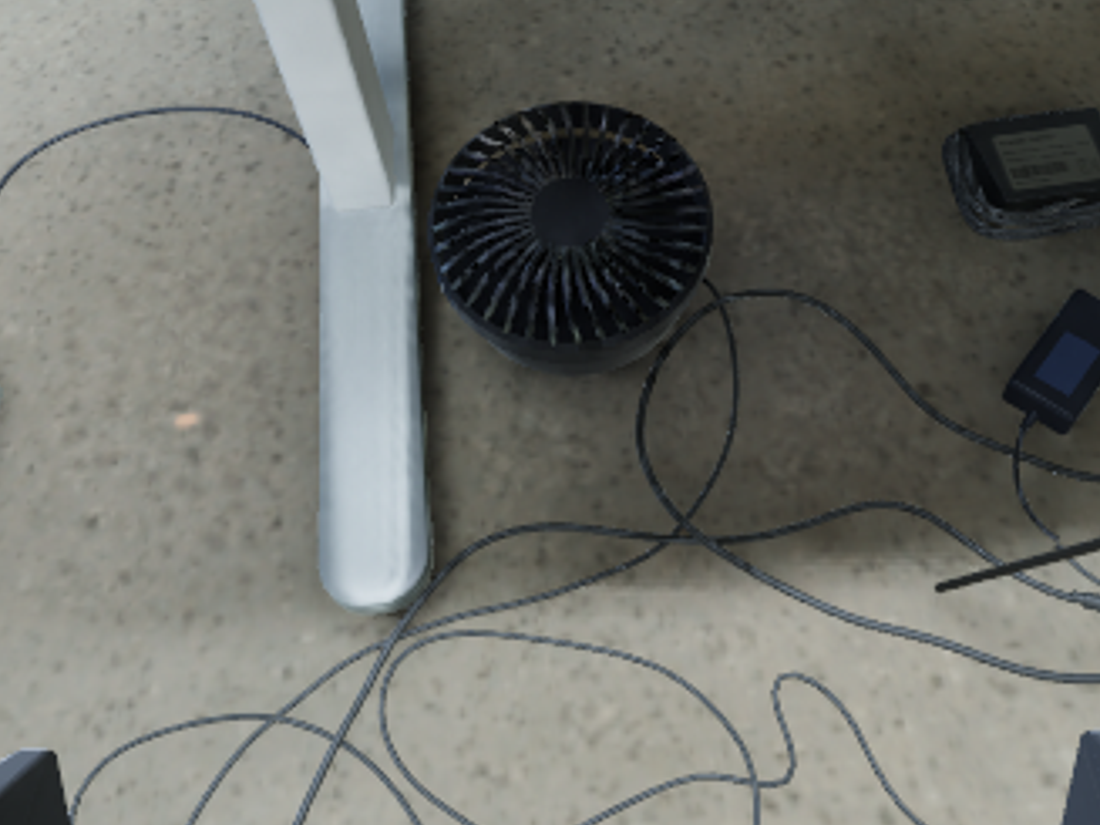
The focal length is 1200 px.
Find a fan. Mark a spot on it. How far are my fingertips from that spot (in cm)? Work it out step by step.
Where the fingertips would meet: at (569, 793), depth ≈ 10.7 cm
Fan: at (610, 257), depth ≈ 84.1 cm
Forward = object depth - fingertip depth = 84.1 - 10.7 = 73.4 cm
Right of the fingertips ≈ 0.9 cm
Down from the fingertips ≈ -7.4 cm
Straight-line distance = √(forward² + right² + down²) = √(73.4² + 0.9² + (-7.4)²) = 73.8 cm
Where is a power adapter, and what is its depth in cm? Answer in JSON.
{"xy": [1074, 163], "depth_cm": 94.0}
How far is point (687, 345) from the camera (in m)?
0.901
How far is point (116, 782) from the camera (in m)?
0.745
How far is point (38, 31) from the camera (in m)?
1.119
